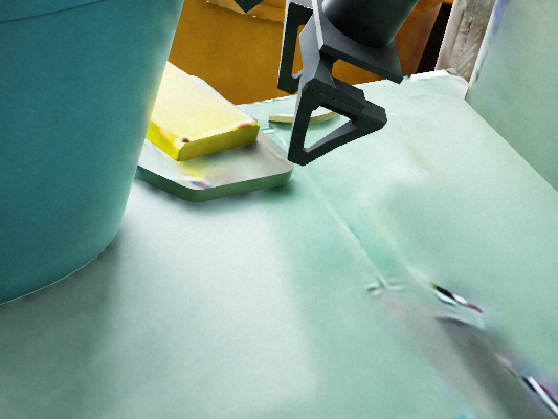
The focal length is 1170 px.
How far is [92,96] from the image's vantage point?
2.223 feet

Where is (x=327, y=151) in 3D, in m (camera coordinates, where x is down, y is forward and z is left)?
(-0.043, 0.862, -0.035)

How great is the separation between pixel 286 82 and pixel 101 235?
0.720ft

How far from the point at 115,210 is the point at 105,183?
0.047 metres

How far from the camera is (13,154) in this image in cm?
66.9

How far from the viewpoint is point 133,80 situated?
701 mm

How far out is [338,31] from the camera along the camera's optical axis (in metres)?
0.828

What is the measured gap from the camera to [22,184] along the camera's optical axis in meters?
0.694

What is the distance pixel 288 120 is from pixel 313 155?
0.395ft

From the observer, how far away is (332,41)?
0.813 m

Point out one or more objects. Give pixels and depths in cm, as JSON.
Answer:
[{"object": "flat slab", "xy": [235, 172], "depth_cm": 89.8}]

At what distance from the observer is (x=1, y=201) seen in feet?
2.277

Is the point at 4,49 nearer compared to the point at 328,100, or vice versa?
the point at 4,49

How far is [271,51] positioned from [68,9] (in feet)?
2.271

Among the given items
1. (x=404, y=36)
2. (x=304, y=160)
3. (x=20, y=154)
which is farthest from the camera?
(x=404, y=36)

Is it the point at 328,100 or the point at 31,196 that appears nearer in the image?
the point at 31,196

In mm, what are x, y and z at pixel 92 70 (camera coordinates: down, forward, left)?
(-78, 661, 105)

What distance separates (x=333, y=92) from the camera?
81.0cm
